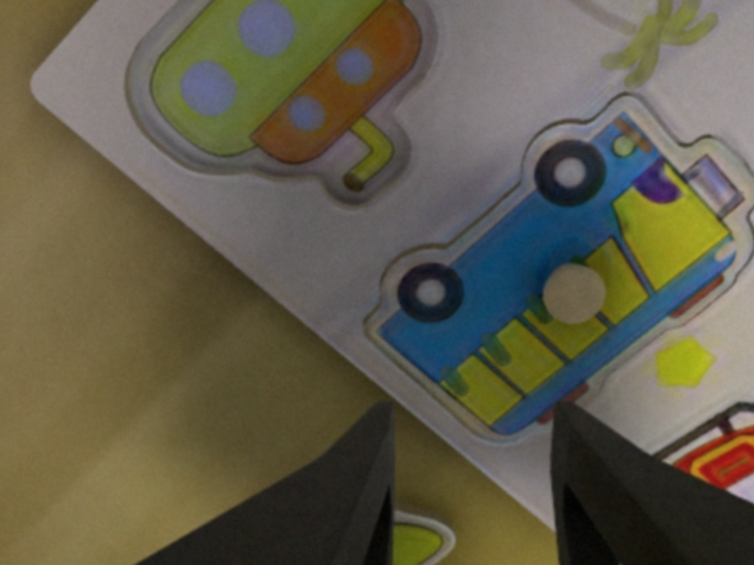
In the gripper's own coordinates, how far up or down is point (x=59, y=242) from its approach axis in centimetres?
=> 1.4 up
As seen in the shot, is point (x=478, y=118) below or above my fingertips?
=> above
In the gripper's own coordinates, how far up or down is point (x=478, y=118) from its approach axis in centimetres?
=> 4.1 up
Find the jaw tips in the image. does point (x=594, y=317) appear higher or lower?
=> higher
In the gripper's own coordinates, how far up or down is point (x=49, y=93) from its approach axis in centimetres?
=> 4.6 up
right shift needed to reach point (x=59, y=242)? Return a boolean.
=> false
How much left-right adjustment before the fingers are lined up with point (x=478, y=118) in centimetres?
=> 0.2 to the right
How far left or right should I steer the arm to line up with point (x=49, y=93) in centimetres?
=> 7.7 to the left
